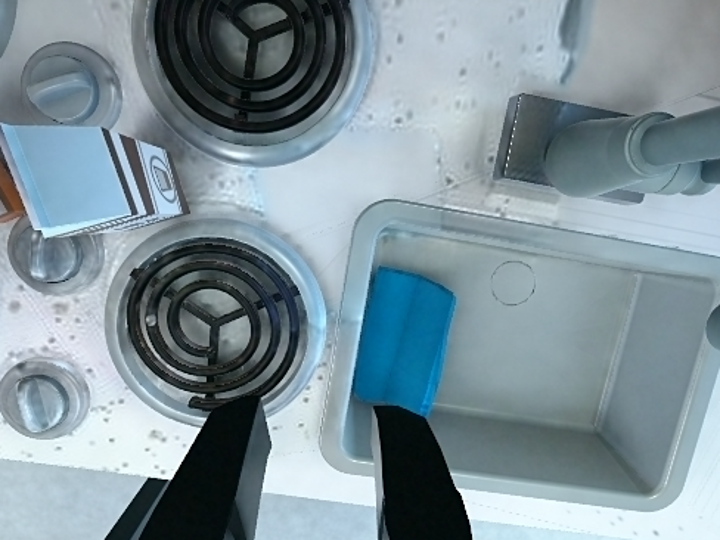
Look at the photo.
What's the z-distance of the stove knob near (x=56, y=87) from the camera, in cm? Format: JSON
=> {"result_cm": 22}
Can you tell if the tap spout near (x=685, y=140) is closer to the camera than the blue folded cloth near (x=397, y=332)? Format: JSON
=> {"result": true}
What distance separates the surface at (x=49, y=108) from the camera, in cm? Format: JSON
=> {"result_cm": 23}
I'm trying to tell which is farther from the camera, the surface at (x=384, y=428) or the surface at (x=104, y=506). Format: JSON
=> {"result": "surface at (x=104, y=506)"}
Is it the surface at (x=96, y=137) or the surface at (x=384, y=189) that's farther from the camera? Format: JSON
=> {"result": "surface at (x=384, y=189)"}
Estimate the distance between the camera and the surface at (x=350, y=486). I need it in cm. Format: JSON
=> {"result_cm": 28}
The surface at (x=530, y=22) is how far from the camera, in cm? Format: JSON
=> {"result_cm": 25}
